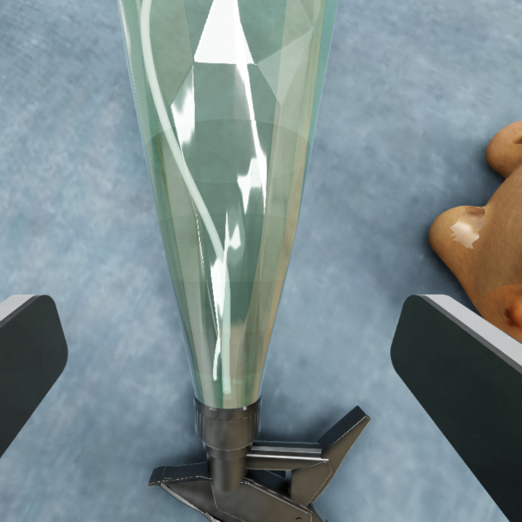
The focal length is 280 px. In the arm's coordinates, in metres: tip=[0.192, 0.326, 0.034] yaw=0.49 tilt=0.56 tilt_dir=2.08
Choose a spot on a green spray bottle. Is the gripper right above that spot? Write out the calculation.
Green spray bottle: pixel (198, 62)
Spot straight below the gripper: (228, 314)
Offset right in the picture ≈ -0.010 m
Offset up in the picture ≈ 0.080 m
Picture right, in the arm's axes = (cos(yaw), sin(yaw)) = (cos(0.49), sin(0.49)) = (0.882, 0.471)
Picture up, in the arm's axes = (-sin(yaw), cos(yaw)) = (-0.471, 0.882)
Move = offset right * picture right + offset up * picture up = -0.010 * (0.882, 0.471) + 0.080 * (-0.471, 0.882) = (-0.046, 0.066) m
New position = tip + move = (0.192, 0.326) + (-0.046, 0.066) = (0.146, 0.392) m
Length of the move = sqrt((-0.046)^2 + 0.066^2) = 0.080 m
Lined up (within 0.02 m)? 0.080 >= 0.02, so no
